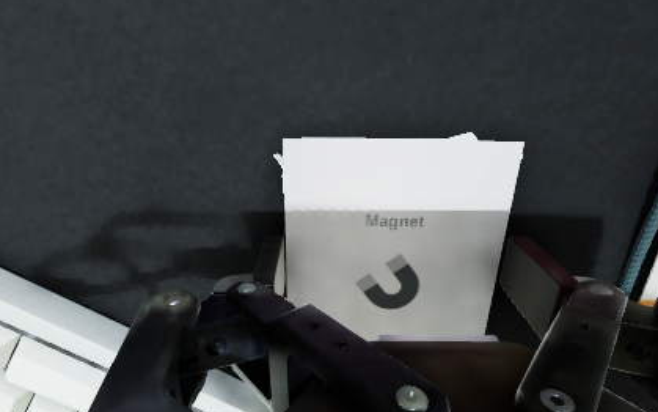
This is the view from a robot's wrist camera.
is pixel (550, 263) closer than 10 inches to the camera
Yes.
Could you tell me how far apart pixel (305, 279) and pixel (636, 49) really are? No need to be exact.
6 inches.
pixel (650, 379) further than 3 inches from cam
Yes.
